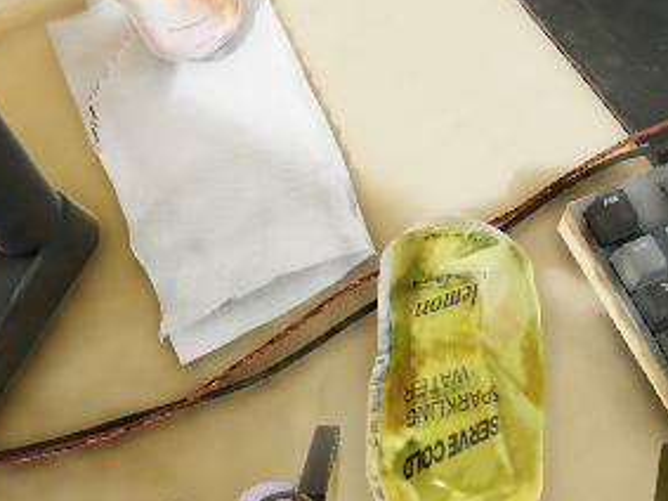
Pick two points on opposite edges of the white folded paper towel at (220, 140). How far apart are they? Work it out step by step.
Real span: about 12.7 cm
Opposite edges: (116, 187), (316, 99)
Apparent span = sqrt((316 - 116)^2 + (187 - 99)^2) = 219 px
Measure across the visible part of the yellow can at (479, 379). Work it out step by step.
Real span: about 6.8 cm
Opposite edges: (370, 379), (542, 379)
Apparent span = 542 - 370 = 172 px
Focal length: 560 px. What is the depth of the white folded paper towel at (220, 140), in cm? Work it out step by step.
Depth = focal length * real span / apparent span = 560 * 12.7 / 219 = 32.5 cm
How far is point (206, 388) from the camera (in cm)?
26.9
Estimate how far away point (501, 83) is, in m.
0.331
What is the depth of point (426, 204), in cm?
30.6
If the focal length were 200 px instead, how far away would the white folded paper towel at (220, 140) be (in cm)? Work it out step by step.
Depth = focal length * real span / apparent span = 200 * 12.7 / 219 = 11.6 cm
